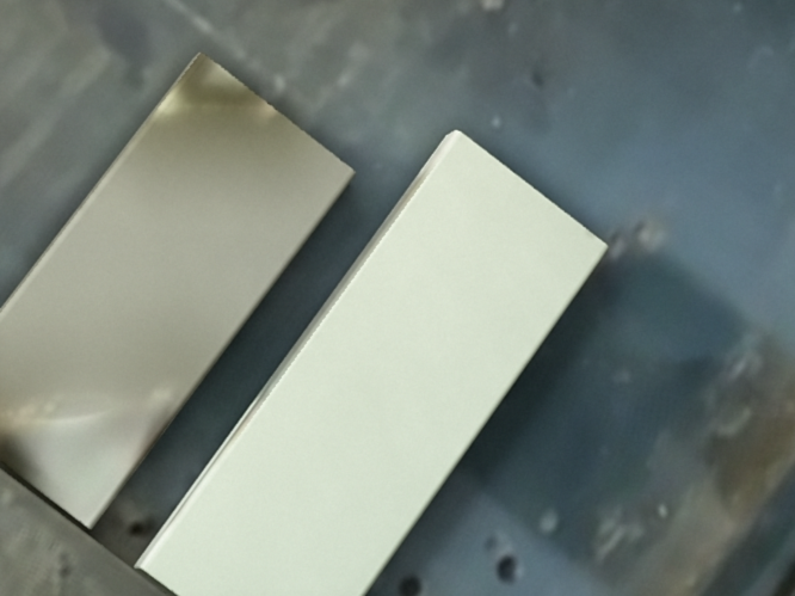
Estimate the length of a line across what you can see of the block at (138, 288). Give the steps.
True size ~ 4.7 cm
Edges: (60, 230), (223, 351)
Size in the image = sqrt((223 - 60)**2 + (351 - 230)**2) = 203 px
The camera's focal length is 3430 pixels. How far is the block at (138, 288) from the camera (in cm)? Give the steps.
Depth = focal length * true size / size in the image = 3430 * 4.7 / 203 = 79.4 cm
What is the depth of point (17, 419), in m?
0.793
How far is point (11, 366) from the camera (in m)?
0.795
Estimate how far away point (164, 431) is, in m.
0.803
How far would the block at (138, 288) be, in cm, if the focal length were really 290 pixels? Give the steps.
Depth = focal length * true size / size in the image = 290 * 4.7 / 203 = 6.7 cm
